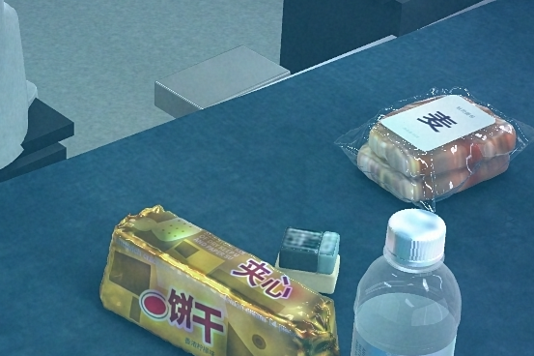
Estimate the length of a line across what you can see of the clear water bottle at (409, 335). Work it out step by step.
Real size ≈ 5.5 cm
Opposite edges: (353, 330), (455, 339)
Size in pixels = √((455 − 353)² + (339 − 330)²) = 102 px
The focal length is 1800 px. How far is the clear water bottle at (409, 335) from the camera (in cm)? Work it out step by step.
Distance = focal length × real size ÷ size in pixels = 1800 × 5.5 ÷ 102 = 97.1 cm
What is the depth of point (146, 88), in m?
2.890
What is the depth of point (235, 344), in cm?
108.7
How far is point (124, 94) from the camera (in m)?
2.873
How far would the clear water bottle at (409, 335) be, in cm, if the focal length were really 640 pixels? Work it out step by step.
Distance = focal length × real size ÷ size in pixels = 640 × 5.5 ÷ 102 = 34.5 cm
